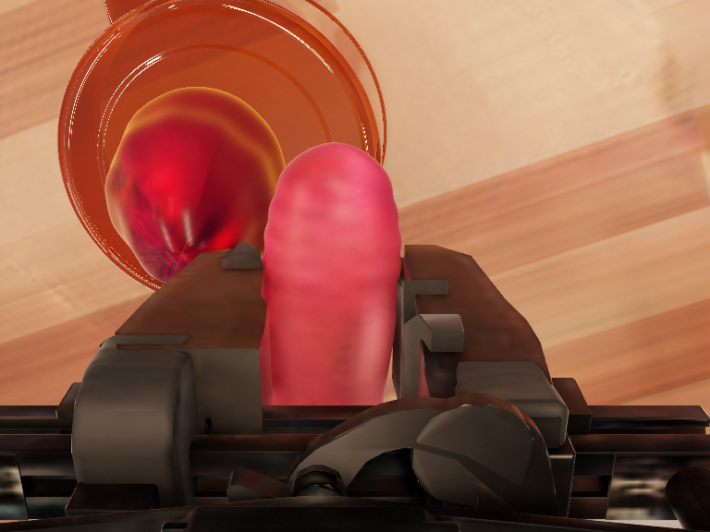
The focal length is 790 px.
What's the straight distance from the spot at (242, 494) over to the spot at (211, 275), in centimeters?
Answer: I get 4.8 cm.
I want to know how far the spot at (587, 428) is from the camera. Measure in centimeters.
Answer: 9.4 cm.
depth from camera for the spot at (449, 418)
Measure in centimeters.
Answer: I'd say 7.9 cm.
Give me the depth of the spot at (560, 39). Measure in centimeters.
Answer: 21.5 cm from the camera.
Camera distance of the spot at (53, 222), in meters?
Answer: 0.236 m, roughly.
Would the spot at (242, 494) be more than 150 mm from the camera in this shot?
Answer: no
